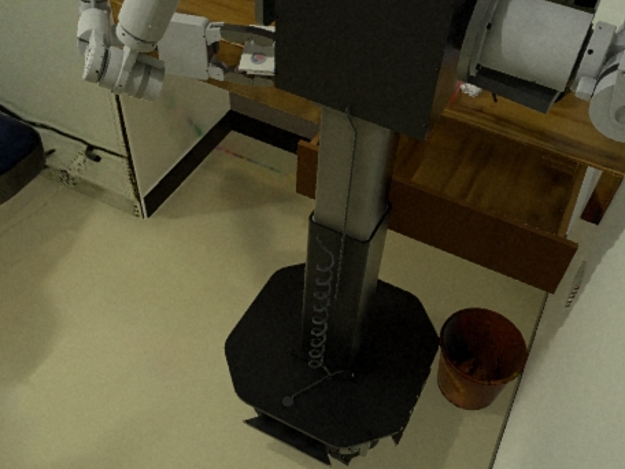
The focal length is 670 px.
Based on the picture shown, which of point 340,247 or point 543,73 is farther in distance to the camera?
point 340,247

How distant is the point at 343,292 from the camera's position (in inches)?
59.45

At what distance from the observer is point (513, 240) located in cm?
137.2

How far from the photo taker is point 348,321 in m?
1.58

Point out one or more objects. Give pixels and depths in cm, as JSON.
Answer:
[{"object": "reddish-brown waste bin", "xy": [479, 372], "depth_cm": 206.7}]

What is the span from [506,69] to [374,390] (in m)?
1.00

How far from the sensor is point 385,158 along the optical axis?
4.082 feet

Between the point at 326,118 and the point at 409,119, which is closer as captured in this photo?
the point at 409,119

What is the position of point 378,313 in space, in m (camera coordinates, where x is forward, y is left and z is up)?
(1.884, -0.188, -0.222)

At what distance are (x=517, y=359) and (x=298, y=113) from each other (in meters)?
0.94

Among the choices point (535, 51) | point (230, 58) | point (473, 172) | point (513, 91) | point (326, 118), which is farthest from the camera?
point (230, 58)

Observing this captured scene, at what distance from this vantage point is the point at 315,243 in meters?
1.44

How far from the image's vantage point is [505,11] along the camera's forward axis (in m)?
0.93

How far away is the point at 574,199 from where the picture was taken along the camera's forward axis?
4.632 feet

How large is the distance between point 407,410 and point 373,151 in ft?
2.59

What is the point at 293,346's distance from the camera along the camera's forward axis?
1.79 meters

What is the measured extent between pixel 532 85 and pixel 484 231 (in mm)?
455

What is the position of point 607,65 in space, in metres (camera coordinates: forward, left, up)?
(0.917, -0.413, 0.237)
